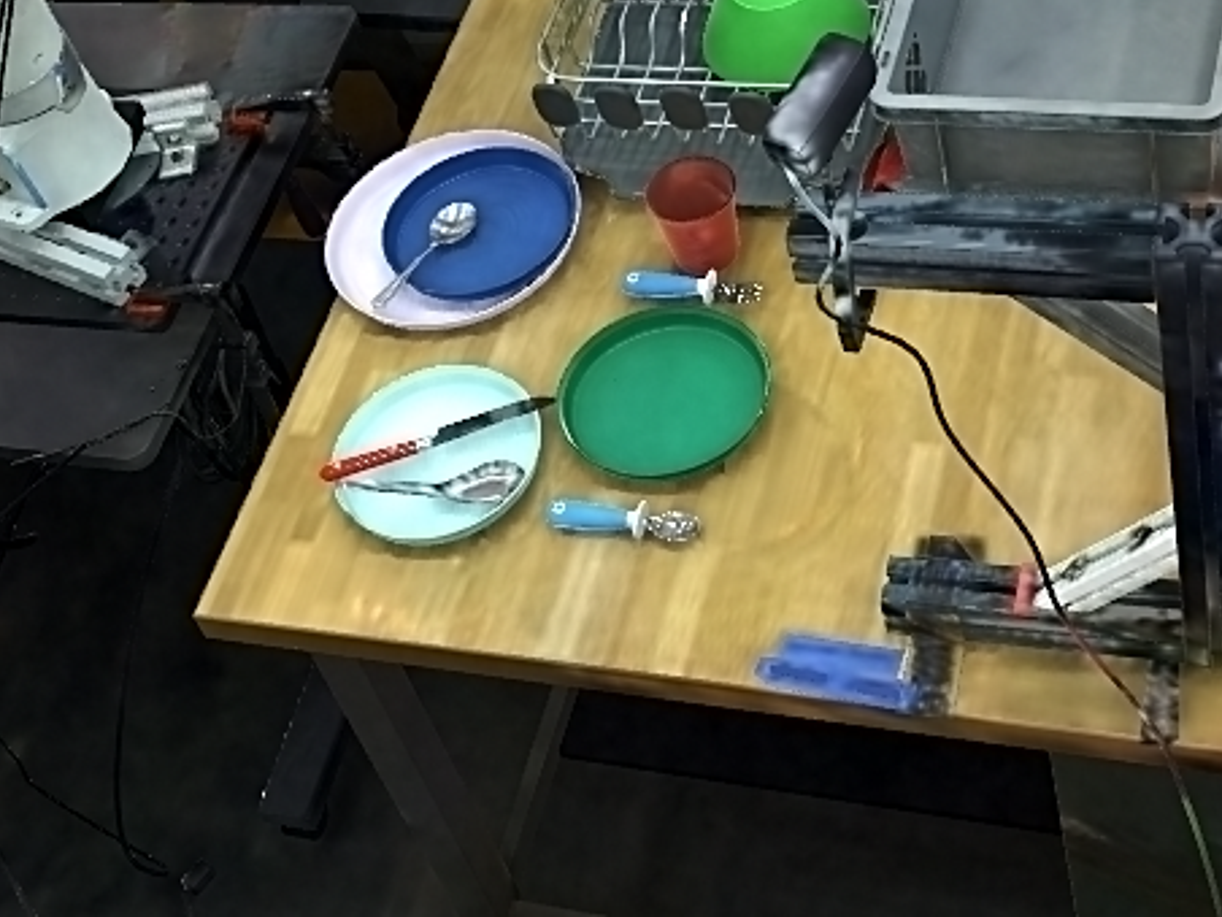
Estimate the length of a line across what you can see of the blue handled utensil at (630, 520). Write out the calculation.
Physical span ≈ 12.4 cm
Edge pixels: (548, 520), (699, 520)
Apparent span = 699 - 548 = 151 px
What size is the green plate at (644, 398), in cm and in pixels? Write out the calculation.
Physical span ≈ 18.1 cm
Edge pixels: (557, 393), (769, 393)
Apparent span = 769 - 557 = 212 px
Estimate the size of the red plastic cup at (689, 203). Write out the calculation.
Physical span ≈ 10.4 cm
Edge pixels: (687, 157), (694, 275)
Apparent span = √((694 - 687)² + (275 - 157)²) = 118 px
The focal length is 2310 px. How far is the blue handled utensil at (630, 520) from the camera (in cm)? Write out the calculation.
Depth = focal length · physical span / apparent span = 2310 · 12.4 / 151 = 189.7 cm
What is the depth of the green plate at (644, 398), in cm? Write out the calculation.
Depth = focal length · physical span / apparent span = 2310 · 18.1 / 212 = 197.2 cm
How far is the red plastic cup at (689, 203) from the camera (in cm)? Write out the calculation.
Depth = focal length · physical span / apparent span = 2310 · 10.4 / 118 = 203.6 cm
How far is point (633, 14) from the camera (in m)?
2.257
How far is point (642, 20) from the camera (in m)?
2.249
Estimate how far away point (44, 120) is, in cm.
215.7
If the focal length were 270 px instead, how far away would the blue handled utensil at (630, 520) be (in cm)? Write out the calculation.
Depth = focal length · physical span / apparent span = 270 · 12.4 / 151 = 22.2 cm
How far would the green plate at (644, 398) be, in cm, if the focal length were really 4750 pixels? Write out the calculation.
Depth = focal length · physical span / apparent span = 4750 · 18.1 / 212 = 405.5 cm
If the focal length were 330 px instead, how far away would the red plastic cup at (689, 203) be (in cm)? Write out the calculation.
Depth = focal length · physical span / apparent span = 330 · 10.4 / 118 = 29.1 cm
